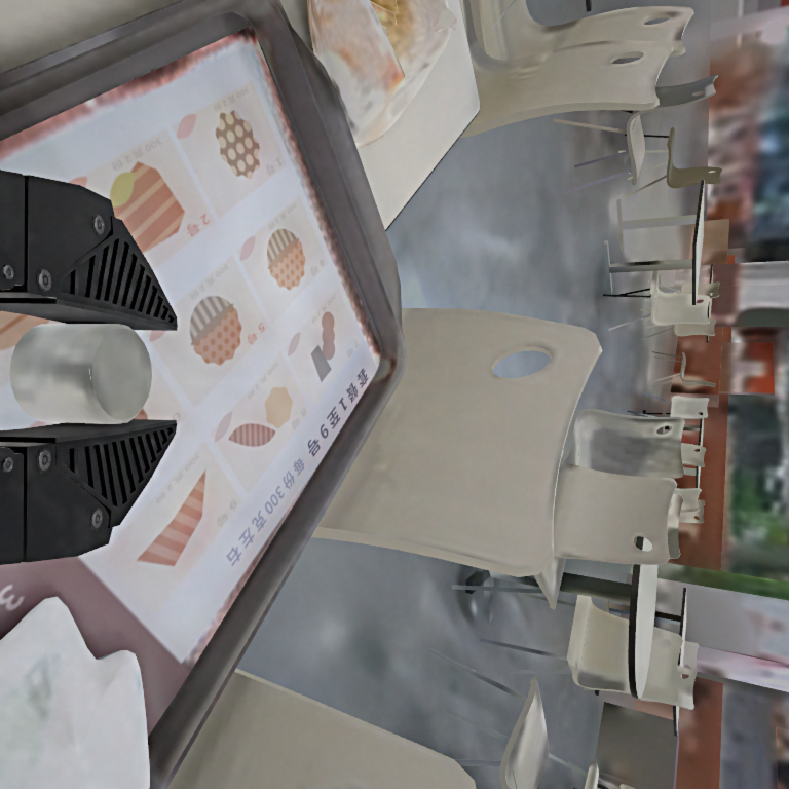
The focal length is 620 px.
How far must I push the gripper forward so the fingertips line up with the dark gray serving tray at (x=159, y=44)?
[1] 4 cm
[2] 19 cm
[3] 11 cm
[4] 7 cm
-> [3] 11 cm
